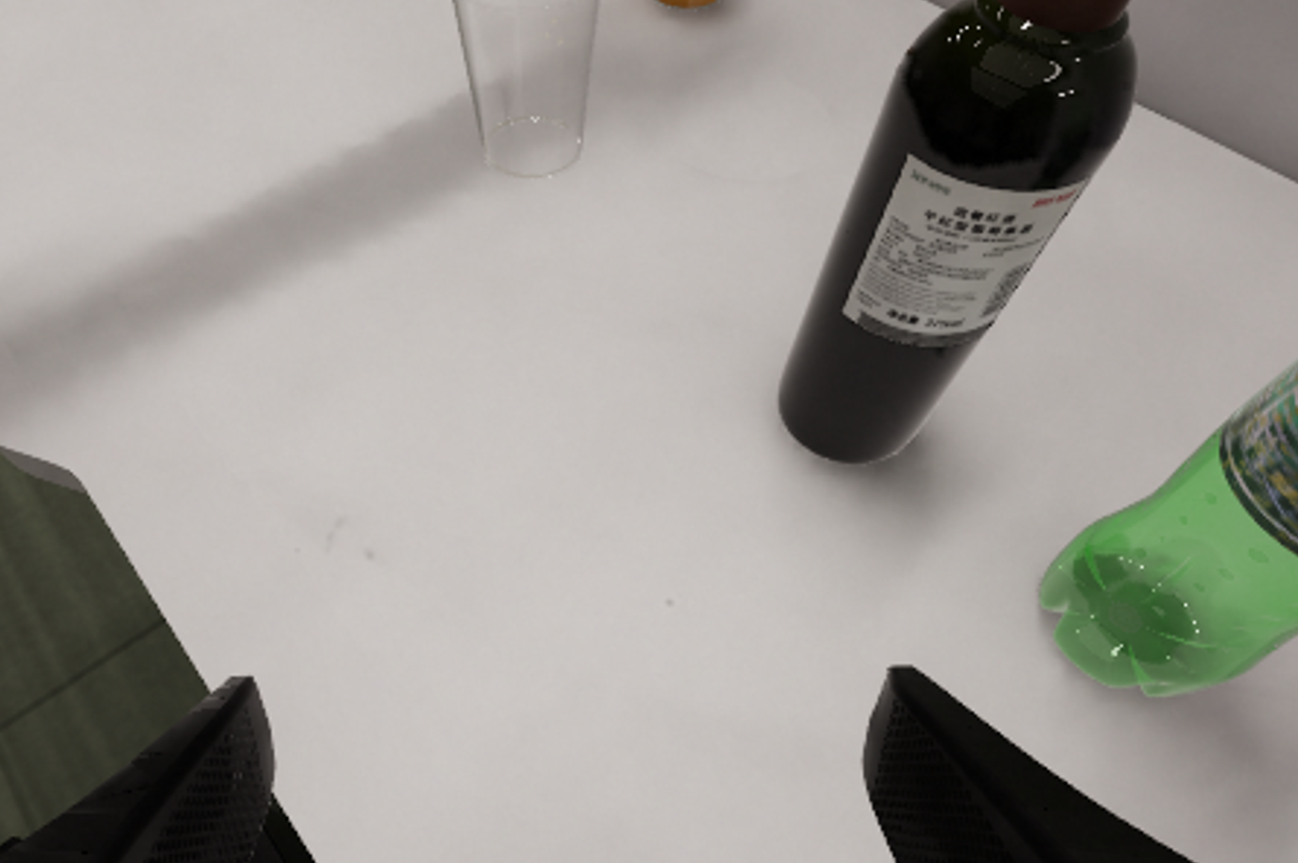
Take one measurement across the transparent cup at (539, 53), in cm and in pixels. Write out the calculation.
True span: about 6.2 cm
Edge pixels: (463, 53), (595, 53)
Apparent span = 595 - 463 = 132 px
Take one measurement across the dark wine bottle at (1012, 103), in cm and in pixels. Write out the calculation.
True span: about 5.8 cm
Edge pixels: (915, 38), (1102, 164)
Apparent span = sqrt((1102 - 915)^2 + (164 - 38)^2) = 225 px
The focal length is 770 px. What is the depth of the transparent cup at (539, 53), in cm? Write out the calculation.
Distance from the camera = focal length * true span / apparent span = 770 * 6.2 / 132 = 36.2 cm
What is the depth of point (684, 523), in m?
0.308
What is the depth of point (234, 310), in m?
0.369
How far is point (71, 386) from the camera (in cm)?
34.6
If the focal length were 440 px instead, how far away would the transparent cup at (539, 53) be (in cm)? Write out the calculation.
Distance from the camera = focal length * true span / apparent span = 440 * 6.2 / 132 = 20.7 cm
